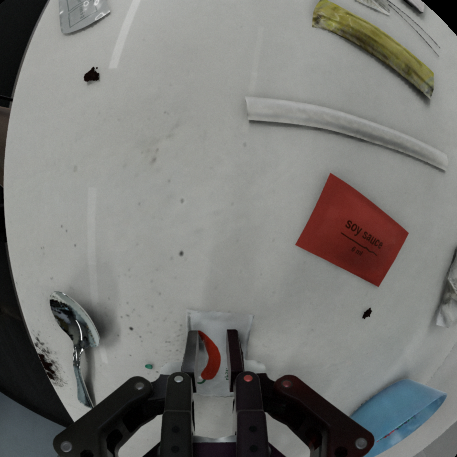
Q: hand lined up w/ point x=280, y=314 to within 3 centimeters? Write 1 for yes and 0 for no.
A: 0
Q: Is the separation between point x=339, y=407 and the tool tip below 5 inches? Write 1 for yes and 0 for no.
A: 0
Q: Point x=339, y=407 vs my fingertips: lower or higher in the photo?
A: Lower
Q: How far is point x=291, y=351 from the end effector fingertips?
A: Approx. 65 millimeters
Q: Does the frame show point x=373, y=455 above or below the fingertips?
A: Below
